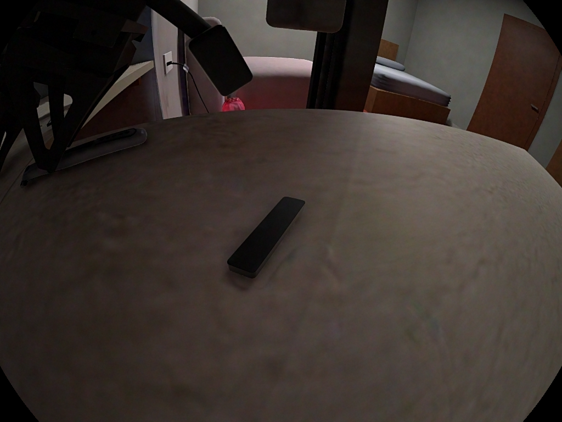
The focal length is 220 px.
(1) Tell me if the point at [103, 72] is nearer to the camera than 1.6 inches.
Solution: no
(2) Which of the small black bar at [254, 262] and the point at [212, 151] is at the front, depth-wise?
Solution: the small black bar at [254, 262]
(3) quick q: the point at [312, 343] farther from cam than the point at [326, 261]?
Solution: no
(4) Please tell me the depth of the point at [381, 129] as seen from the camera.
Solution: about 6.9 inches
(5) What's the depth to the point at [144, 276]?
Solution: about 2.6 inches
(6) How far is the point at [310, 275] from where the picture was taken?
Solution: about 2.9 inches
